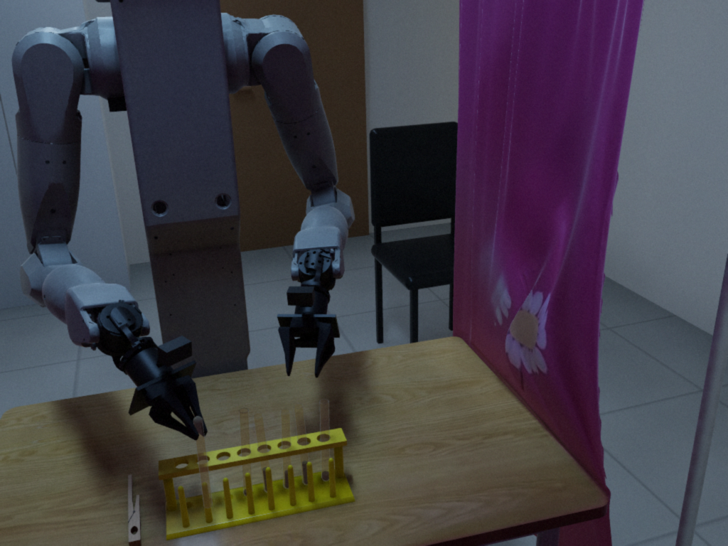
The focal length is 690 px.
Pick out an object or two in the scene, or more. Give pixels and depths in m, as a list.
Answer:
- magenta curtain (515,233): 1.289 m
- clear test tube (203,459): 1.019 m
- yellow test tube rack (233,512): 1.085 m
- wooden test tube holder (134,517): 1.075 m

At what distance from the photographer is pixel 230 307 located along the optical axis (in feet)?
4.901

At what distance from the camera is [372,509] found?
1.094 metres

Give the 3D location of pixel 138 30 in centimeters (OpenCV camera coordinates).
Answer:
(-39.2, -42.0, 119.7)

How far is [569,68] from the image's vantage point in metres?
1.119

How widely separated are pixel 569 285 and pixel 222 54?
0.736 meters

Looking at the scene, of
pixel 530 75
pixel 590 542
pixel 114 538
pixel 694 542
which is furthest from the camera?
pixel 694 542

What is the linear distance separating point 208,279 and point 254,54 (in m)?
0.468

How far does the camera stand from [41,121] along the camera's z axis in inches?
50.27

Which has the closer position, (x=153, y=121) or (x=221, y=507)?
(x=221, y=507)

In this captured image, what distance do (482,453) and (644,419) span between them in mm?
1617

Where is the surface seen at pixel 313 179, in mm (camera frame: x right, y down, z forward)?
(-120, -222, 1634)

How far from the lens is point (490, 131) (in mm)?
1337

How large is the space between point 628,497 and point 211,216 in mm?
1634

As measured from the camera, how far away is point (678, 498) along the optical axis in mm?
2176

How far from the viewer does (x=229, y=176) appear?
4.378 ft

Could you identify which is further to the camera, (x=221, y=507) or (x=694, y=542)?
(x=694, y=542)

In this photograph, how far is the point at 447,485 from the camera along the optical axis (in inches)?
44.93
